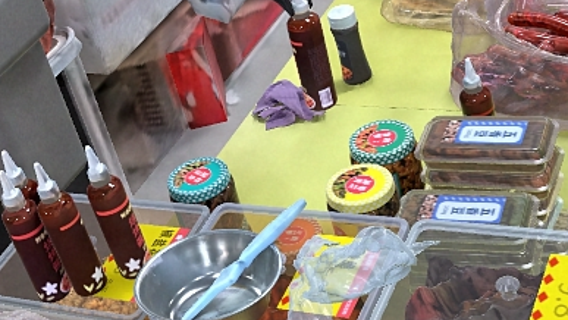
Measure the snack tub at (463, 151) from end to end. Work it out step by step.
Actual span ≈ 18.6 cm
Endpoints: (417, 144), (554, 144)
Span in the image = 554 - 417 = 137 px
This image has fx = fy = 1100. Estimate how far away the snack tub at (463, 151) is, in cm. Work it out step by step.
Distance = focal length × actual span / span in the image = 1100 × 18.6 / 137 = 149.3 cm
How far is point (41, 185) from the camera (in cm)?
145.0
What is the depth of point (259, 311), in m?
1.357
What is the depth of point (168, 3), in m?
3.323
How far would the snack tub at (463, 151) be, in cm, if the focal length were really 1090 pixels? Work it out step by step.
Distance = focal length × actual span / span in the image = 1090 × 18.6 / 137 = 148.0 cm
